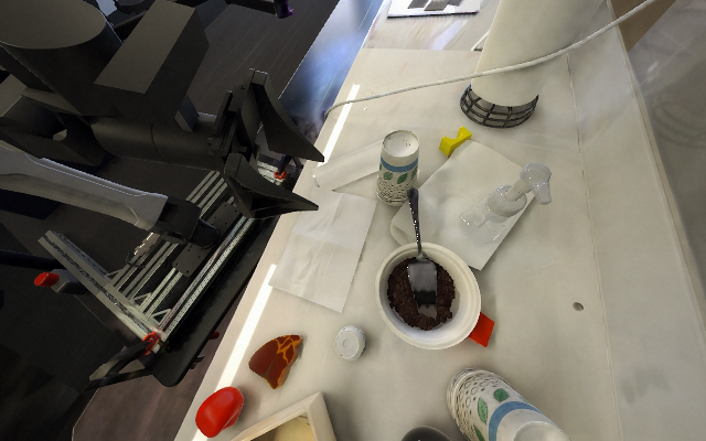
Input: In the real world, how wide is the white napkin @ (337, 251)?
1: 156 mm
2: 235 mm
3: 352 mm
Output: 1
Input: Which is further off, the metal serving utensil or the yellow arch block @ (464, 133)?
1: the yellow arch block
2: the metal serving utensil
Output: 1
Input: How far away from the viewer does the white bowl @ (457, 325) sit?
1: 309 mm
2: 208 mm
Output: 1
